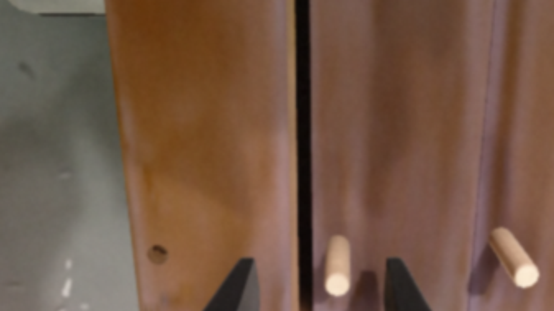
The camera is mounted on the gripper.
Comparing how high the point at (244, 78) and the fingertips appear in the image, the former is higher.
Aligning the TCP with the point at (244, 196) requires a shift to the left.
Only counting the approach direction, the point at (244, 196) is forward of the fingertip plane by 1.8 cm.
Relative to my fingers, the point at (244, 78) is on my left.
